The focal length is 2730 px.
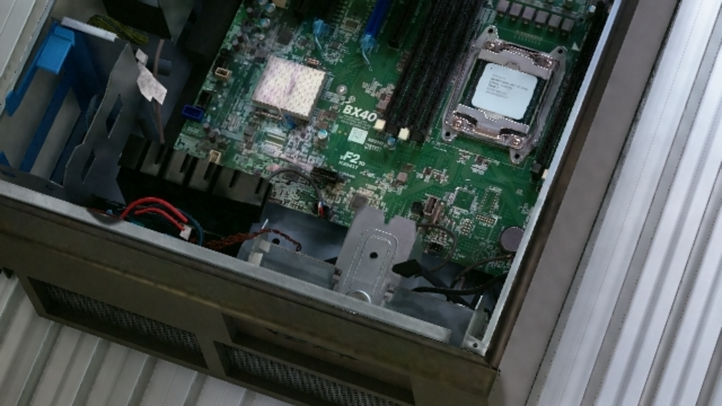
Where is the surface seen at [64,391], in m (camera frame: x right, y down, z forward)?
(-0.223, 0.142, 2.056)

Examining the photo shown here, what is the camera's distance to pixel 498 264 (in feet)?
6.695

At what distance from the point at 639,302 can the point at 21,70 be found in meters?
0.489

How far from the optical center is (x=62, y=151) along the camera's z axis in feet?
6.883

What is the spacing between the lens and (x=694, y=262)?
2.057 metres

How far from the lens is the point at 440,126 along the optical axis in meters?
2.090

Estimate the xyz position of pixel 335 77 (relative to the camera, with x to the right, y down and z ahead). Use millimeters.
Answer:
(-20, -98, 2117)

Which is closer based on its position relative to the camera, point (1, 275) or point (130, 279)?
point (130, 279)

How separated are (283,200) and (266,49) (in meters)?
0.131

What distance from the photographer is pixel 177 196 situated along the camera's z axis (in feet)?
6.558

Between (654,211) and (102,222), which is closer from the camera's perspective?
(102,222)

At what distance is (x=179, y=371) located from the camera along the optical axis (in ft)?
6.738

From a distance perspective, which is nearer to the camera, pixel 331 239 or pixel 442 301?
pixel 442 301

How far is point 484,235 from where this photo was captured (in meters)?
2.051

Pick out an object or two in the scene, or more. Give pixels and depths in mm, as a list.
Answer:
- cpu [494,91]: 2091 mm

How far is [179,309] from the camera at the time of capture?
1.927 meters

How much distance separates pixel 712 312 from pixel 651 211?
9.6 cm

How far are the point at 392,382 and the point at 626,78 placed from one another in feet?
0.952
